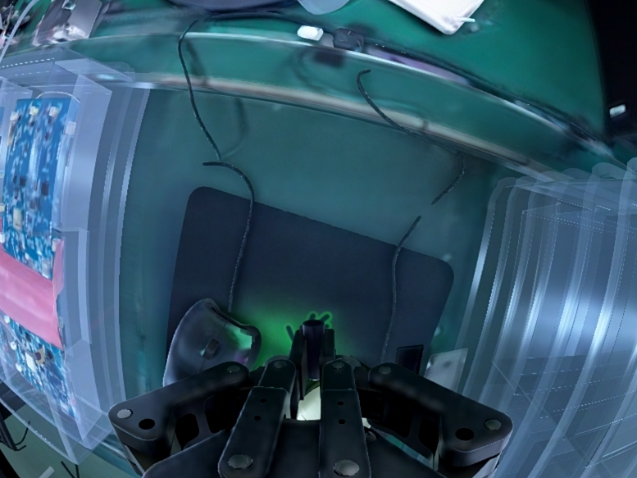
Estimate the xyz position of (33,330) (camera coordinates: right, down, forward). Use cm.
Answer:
(-24.2, 7.9, 16.8)

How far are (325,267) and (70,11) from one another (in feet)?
1.113

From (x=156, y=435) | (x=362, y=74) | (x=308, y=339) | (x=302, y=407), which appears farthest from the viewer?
(x=302, y=407)

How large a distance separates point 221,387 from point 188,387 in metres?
0.013

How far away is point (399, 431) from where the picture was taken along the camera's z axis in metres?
0.098

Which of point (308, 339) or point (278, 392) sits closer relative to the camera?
point (278, 392)

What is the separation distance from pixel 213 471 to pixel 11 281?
10.90 inches

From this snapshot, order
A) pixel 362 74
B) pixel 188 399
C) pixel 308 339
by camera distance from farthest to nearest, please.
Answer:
pixel 362 74, pixel 308 339, pixel 188 399

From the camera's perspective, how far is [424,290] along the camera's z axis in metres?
0.207

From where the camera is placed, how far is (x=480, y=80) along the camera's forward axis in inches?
7.08

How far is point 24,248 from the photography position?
179 mm

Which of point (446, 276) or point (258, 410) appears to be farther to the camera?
point (446, 276)

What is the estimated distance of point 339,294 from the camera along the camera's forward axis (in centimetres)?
21.2

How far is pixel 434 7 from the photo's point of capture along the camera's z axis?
160 millimetres

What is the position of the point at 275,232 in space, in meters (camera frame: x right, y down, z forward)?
(-0.029, -0.004, 0.208)

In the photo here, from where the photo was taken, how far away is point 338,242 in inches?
8.12

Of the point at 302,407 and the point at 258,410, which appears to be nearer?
the point at 258,410

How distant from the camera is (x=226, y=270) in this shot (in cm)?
21.4

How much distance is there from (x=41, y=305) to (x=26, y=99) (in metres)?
0.179

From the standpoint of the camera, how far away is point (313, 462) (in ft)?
0.216

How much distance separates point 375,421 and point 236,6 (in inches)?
10.76

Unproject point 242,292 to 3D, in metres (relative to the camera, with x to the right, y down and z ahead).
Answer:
(-0.056, 0.039, 0.216)

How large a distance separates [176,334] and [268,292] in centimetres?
7.9
